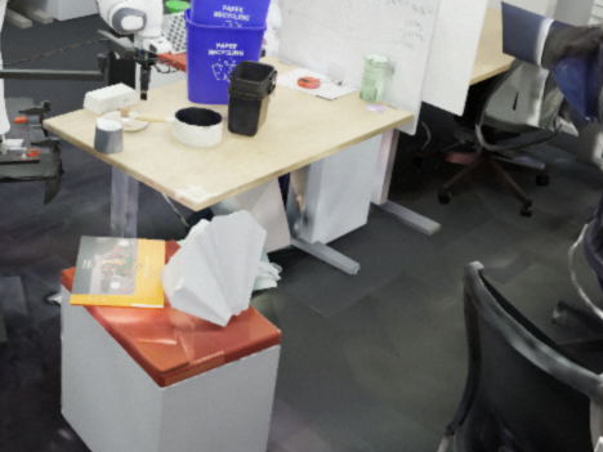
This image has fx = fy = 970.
Out of the light green patterned container at pixel (x=374, y=74) and the white pot at pixel (x=190, y=133), which one is the farther away? Answer: The light green patterned container sits farther back.
How far into the scene is the orange food box at pixel (x=111, y=280), counting from the camera? Answer: Somewhere near 9.0 ft.
how about the surface at (x=162, y=298), is it farther than 5.8 ft from the camera
Yes or no? Answer: yes
